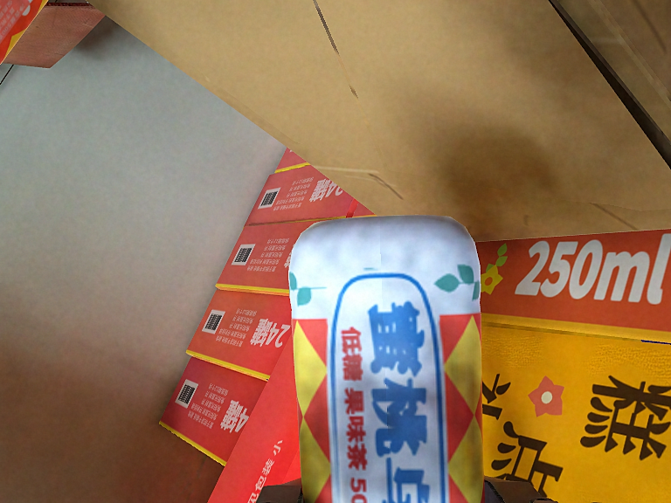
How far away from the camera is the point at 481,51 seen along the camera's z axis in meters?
0.28

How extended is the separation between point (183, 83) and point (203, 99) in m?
0.03

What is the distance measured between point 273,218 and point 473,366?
2.265ft

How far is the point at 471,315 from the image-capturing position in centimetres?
17.2

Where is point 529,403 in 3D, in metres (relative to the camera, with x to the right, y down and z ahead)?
(0.127, 0.099, 0.400)

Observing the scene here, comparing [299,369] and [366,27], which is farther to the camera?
[366,27]

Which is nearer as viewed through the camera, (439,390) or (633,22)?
(439,390)

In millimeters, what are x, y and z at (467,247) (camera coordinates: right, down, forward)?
(38, -1, 174)

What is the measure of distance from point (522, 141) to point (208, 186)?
0.62 metres

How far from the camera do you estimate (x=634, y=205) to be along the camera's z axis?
1.130ft

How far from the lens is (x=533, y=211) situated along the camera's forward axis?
0.40 meters

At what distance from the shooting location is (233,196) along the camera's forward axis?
903 millimetres

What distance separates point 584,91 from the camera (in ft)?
0.91

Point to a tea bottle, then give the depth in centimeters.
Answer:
(360, 322), 17.2 centimeters

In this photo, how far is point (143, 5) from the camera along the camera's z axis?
1.181ft

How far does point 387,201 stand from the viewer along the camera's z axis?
47.1cm

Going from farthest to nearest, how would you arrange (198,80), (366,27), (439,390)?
(198,80) > (366,27) > (439,390)

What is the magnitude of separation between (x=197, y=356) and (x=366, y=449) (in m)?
0.67
